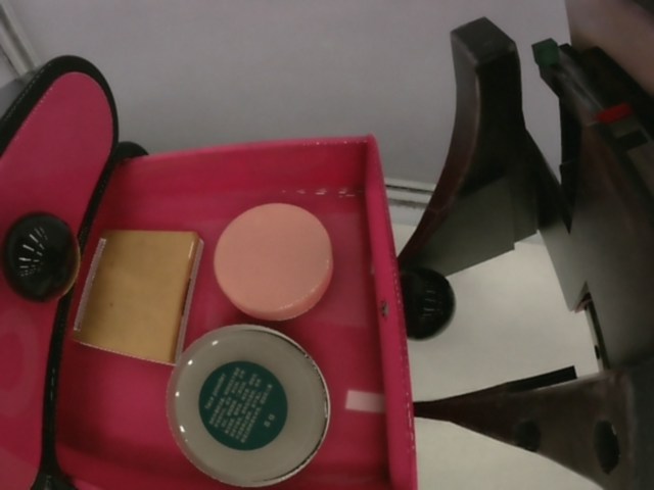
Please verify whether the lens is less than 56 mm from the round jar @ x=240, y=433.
no

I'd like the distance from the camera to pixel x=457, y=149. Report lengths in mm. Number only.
93

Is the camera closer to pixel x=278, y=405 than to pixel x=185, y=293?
yes

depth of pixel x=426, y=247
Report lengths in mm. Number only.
119

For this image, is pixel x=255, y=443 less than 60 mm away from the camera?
no

